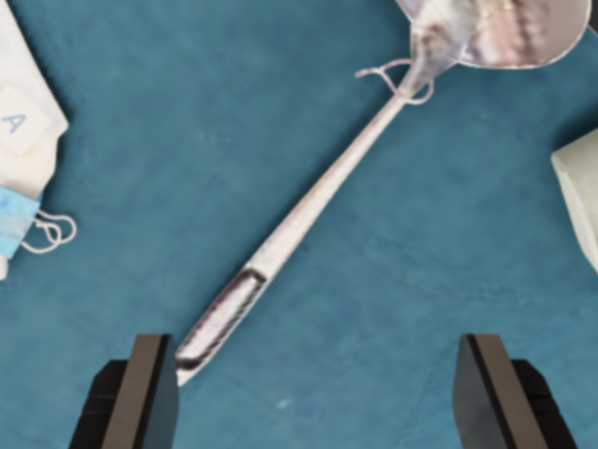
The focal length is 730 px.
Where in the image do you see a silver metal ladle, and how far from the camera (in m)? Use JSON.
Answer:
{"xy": [468, 4], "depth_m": 0.284}

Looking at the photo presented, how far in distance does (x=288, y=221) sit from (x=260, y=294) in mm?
45

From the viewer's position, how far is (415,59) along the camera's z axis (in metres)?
0.27

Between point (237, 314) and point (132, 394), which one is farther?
point (237, 314)

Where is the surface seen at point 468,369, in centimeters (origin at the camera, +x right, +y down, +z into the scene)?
(3.3, 2.8, 14.4)

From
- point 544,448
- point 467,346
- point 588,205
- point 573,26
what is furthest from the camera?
point 588,205

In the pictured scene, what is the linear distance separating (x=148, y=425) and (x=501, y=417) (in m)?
0.06

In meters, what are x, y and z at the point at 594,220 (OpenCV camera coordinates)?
(0.117, -0.002, 0.289)

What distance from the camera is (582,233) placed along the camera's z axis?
310mm

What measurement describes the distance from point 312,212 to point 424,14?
0.304ft

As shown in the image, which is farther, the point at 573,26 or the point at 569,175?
the point at 569,175

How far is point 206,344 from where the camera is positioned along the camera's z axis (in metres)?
0.36

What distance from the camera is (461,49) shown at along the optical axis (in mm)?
276

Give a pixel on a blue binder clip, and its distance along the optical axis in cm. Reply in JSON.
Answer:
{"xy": [3, 218], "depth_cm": 30.7}

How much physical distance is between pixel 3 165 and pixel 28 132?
0.02 meters

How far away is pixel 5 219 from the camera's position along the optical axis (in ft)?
1.01

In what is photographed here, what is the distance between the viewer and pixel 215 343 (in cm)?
35.8

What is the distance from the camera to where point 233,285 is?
0.34 m

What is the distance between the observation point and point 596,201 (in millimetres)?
282
